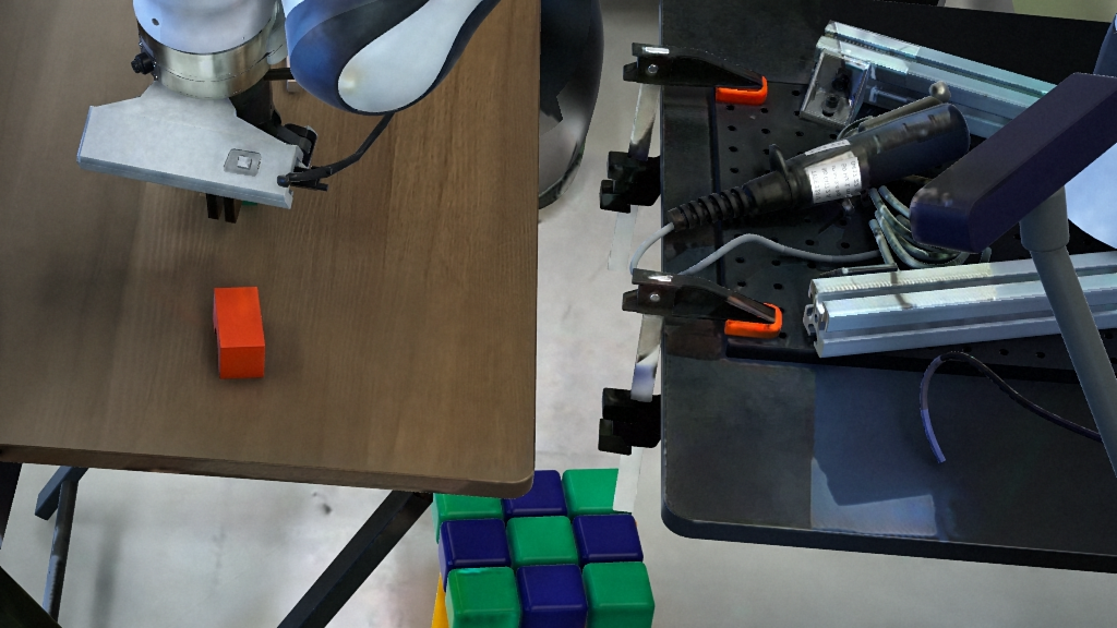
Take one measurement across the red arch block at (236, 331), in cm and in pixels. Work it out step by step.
Real span ≈ 3.0 cm
Edges: (217, 334), (262, 329)
Span in pixels = √((262 − 217)² + (334 − 329)²) = 45 px
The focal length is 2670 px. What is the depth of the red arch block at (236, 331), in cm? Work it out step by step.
Distance = focal length × real span ÷ span in pixels = 2670 × 3.0 ÷ 45 = 178.0 cm
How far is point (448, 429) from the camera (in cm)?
175.9
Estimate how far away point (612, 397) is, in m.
1.859
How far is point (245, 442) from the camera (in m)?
1.730
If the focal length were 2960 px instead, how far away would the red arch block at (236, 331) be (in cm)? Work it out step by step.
Distance = focal length × real span ÷ span in pixels = 2960 × 3.0 ÷ 45 = 197.3 cm
